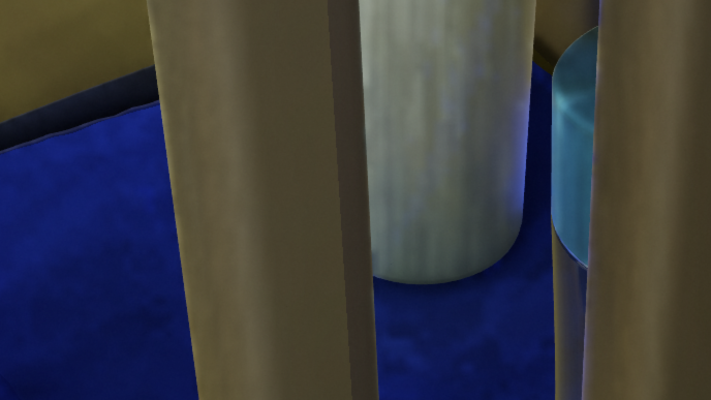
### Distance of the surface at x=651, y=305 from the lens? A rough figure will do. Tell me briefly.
I'd say 26 cm.

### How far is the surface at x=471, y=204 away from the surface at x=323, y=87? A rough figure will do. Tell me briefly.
approx 31 cm

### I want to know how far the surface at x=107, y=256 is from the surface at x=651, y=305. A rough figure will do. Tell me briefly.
That's roughly 28 cm.

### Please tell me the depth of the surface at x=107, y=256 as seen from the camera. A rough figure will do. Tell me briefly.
Depth: 52 cm.

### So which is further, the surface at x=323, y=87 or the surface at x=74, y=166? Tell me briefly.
I'd go with the surface at x=74, y=166.

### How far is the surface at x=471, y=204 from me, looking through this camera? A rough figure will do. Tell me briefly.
51 cm or so.

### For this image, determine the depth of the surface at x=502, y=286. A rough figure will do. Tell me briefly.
About 52 cm from the camera.

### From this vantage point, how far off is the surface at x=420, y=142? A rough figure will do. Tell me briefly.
It's roughly 50 cm from the lens.

